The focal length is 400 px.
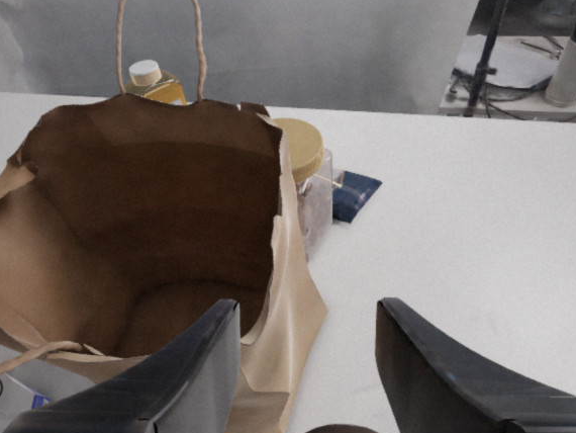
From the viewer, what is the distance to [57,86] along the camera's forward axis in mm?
1251

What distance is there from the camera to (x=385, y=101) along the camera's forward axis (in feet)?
3.333

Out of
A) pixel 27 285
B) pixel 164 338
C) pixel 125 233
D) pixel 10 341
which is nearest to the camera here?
pixel 10 341

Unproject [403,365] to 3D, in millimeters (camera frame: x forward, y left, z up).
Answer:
(97, -28, -37)

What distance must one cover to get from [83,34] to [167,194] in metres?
0.953

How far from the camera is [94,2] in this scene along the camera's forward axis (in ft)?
3.326

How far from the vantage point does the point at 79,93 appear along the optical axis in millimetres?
1247

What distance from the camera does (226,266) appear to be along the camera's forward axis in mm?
472

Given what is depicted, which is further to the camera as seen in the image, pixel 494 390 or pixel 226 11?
pixel 226 11

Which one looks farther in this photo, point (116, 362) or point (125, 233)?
point (125, 233)

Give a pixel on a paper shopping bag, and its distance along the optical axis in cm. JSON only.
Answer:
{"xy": [179, 182], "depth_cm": 38.1}

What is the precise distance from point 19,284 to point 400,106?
0.882 meters

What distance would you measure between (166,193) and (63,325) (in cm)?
15.1

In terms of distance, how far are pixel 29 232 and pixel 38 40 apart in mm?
1076

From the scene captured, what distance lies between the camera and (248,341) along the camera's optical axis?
16.3 centimetres

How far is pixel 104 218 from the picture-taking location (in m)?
0.391

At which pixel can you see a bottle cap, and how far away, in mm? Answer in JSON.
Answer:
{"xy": [148, 78], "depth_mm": 560}

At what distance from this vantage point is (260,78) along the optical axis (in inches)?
42.74

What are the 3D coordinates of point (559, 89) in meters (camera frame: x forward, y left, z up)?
(0.903, -0.622, 0.291)
